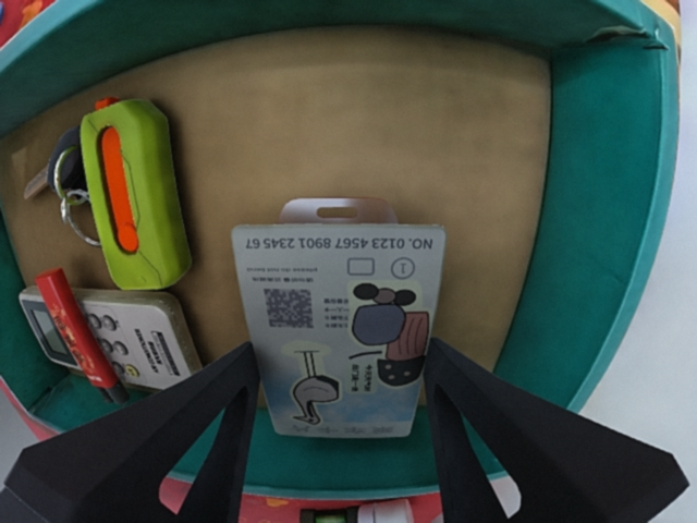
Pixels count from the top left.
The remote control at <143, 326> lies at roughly 108 mm from the camera.
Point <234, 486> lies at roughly 63 mm from the camera.
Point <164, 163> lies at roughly 86 mm from the camera.
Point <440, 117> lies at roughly 91 mm from the camera.
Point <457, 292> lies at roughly 120 mm from the camera.
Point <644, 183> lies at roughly 54 mm from the camera.
